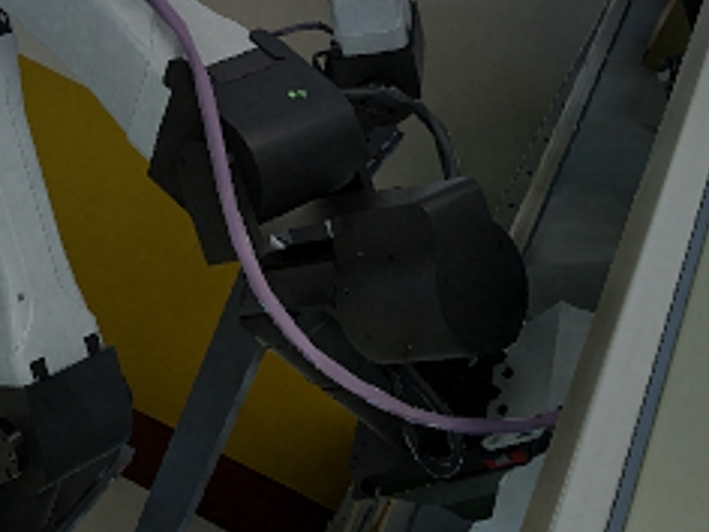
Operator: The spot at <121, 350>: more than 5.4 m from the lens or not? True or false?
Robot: false
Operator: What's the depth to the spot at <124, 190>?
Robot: 2.35 m
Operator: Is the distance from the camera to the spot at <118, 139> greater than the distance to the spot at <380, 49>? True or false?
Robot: true
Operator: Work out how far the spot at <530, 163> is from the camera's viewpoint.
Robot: 2.05 m
